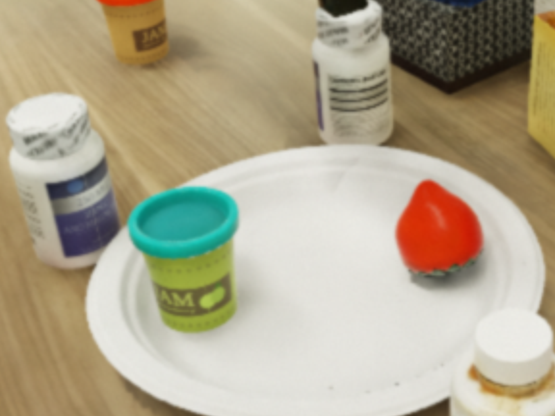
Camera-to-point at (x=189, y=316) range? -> 500 millimeters
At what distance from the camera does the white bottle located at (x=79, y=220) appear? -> 545 millimeters
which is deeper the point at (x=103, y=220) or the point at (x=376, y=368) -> The point at (x=103, y=220)
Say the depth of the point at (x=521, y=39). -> 688 millimeters
